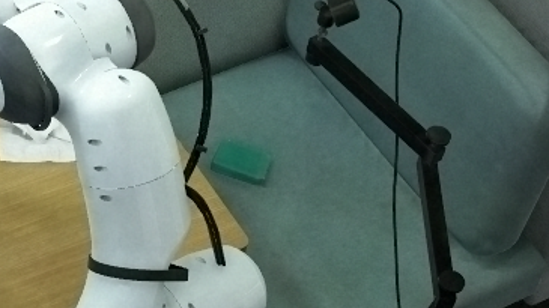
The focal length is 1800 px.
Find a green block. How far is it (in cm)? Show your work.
Pixel: (224, 158)
Edges: (215, 153), (266, 170)
Apparent span = √((266 - 215)² + (170 - 153)²) = 54 px
True span ≈ 9.2 cm
Distance = focal length × true span / apparent span = 1800 × 9.2 / 54 = 306.7 cm
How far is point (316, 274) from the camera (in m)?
2.976
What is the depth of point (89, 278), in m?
1.968
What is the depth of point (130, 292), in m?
1.930
